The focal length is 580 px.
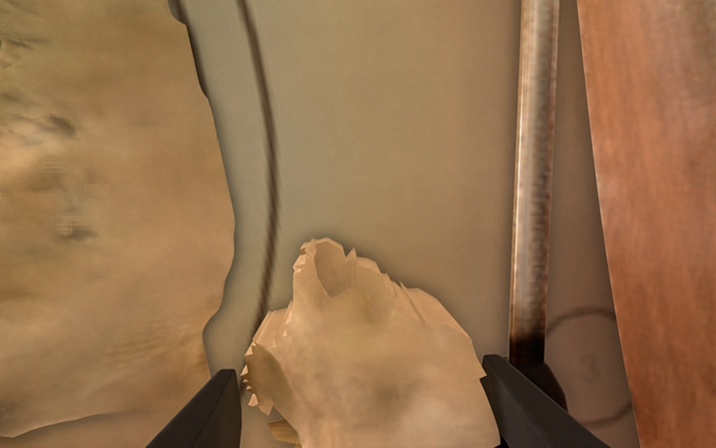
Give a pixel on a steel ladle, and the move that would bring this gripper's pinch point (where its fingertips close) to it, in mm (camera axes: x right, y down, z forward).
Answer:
[531,346], offset (38, -5, 13)

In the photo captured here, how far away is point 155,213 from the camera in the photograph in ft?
0.382

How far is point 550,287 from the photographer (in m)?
0.139

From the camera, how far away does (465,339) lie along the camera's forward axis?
0.101 meters

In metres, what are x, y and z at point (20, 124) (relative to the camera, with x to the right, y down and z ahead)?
(-0.062, -0.018, 0.106)

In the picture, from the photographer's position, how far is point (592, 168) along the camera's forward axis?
0.137 meters

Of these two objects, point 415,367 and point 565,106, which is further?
point 565,106

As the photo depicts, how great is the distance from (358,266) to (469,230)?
0.032 m

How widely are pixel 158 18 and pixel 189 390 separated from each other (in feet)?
0.267

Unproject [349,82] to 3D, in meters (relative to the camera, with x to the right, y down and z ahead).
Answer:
(-0.002, -0.033, 0.134)

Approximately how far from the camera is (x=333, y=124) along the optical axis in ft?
0.442

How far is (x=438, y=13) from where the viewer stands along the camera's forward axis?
0.134 m

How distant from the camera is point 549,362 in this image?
140 millimetres

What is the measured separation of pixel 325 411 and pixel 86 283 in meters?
0.049

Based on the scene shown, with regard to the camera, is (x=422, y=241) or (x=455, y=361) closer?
(x=455, y=361)

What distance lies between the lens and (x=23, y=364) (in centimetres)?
9.6
